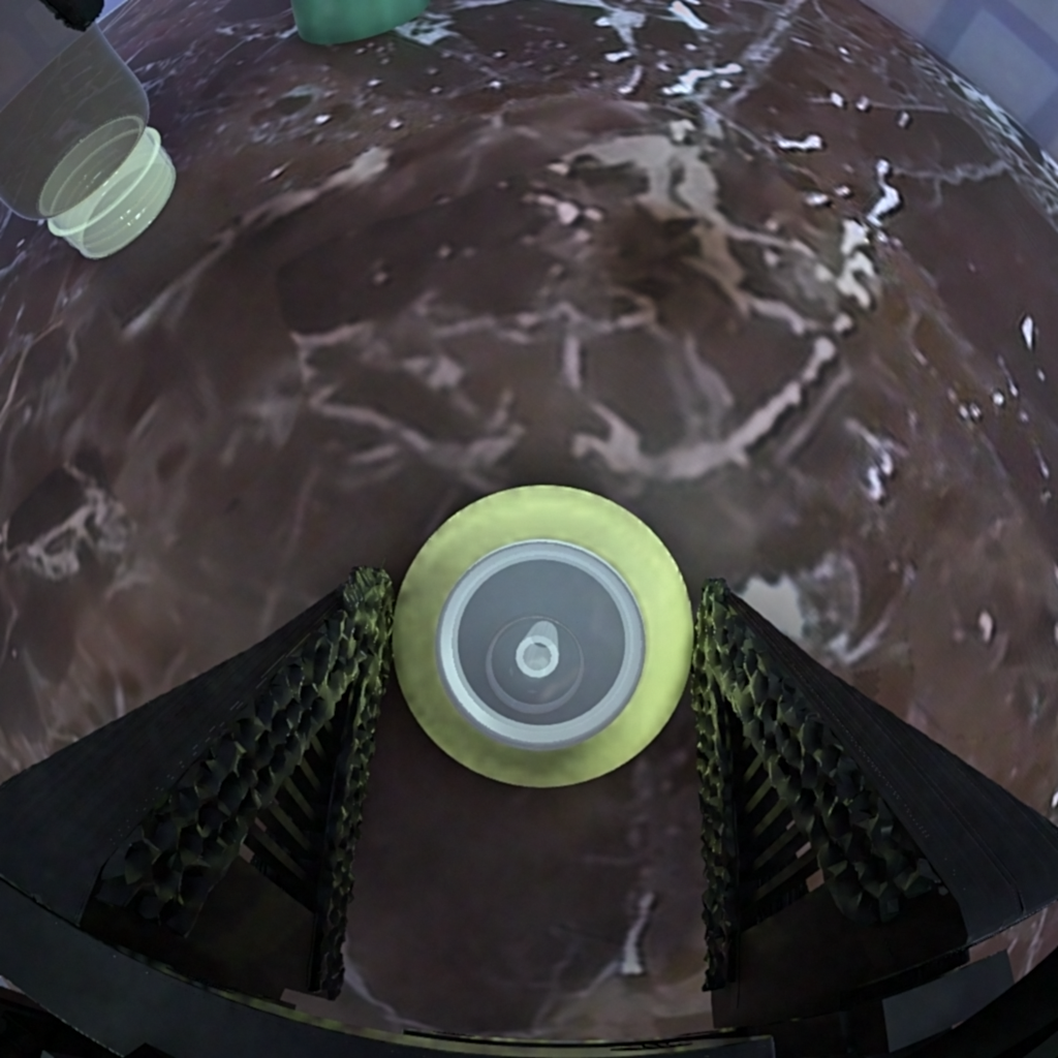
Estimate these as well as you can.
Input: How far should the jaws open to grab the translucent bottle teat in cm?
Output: 3
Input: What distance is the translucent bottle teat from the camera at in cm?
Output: 6
